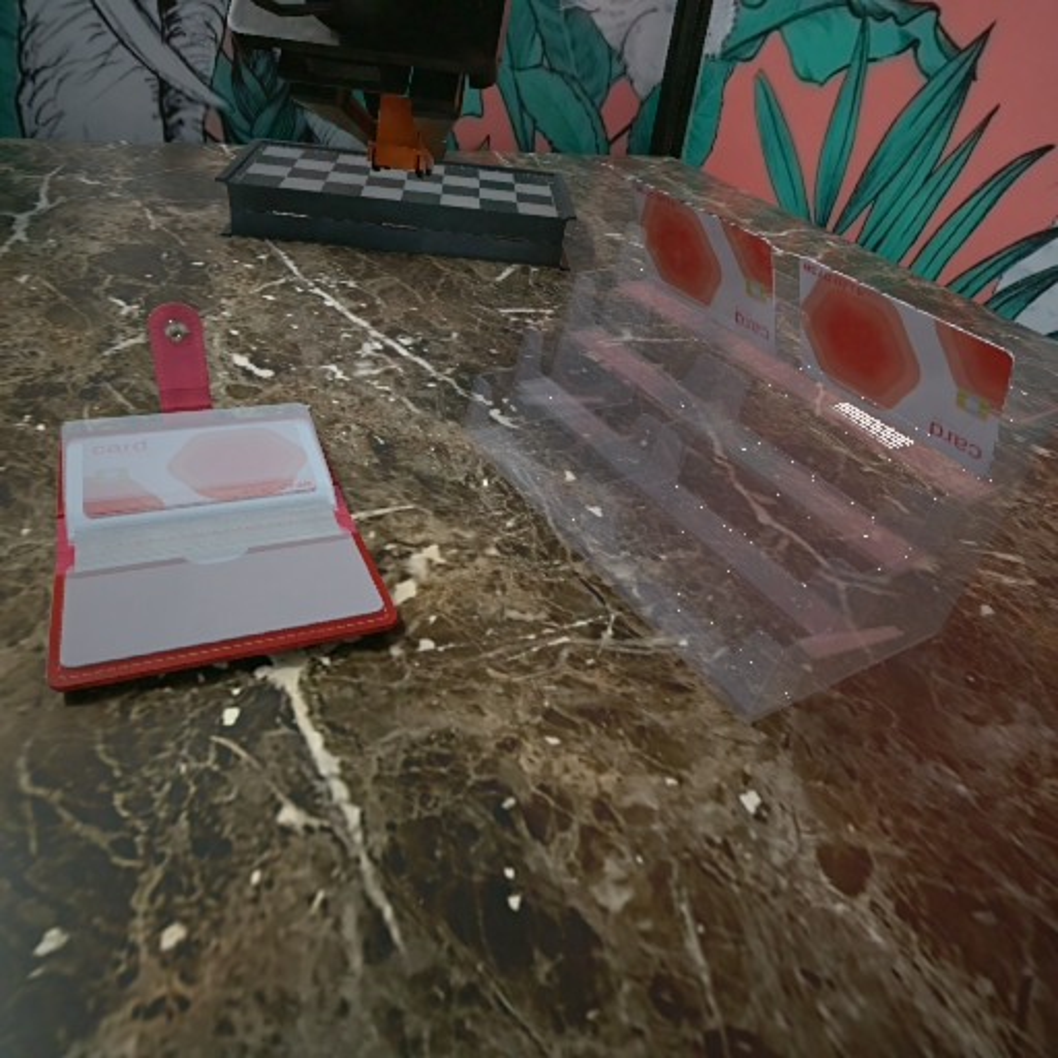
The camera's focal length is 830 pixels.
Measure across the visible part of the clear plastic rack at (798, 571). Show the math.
Physical size ≈ 21.3 cm
Edge pixels: (604, 268), (949, 613)
Size in pixels = sqrt((949 - 604)^2 + (613 - 268)^2) = 488 px
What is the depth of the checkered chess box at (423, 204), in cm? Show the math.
Physical size ≈ 24.0 cm
Edge pixels: (225, 185), (576, 220)
Size in pixels = sqrt((576 - 225)^2 + (220 - 185)^2) = 353 px
Distance = focal length * physical size / size in pixels = 830 * 24.0 / 353 = 56.4 cm
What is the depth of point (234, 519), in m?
0.321
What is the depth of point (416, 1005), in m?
0.190
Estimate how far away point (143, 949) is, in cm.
19.2
